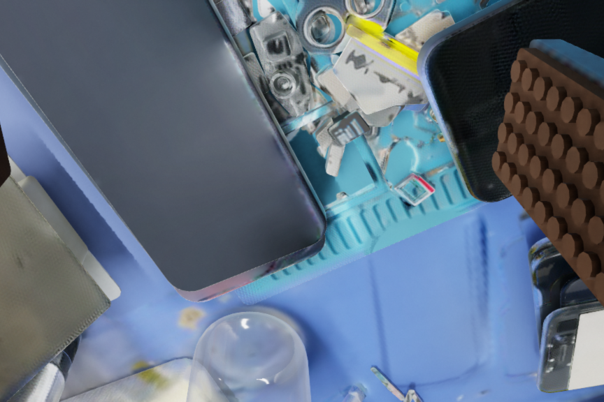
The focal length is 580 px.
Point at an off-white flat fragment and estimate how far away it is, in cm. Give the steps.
Location: (363, 70)
Edges: (361, 109), (396, 49)
Span in the image = √((396 - 361)² + (109 - 49)²) = 69 px
True span ≈ 2.5 cm
Distance from the camera = focal length · true span / span in the image = 580 · 2.5 / 69 = 21.0 cm
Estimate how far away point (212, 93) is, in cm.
20.3
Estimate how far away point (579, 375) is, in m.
0.277
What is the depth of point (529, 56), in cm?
8.2
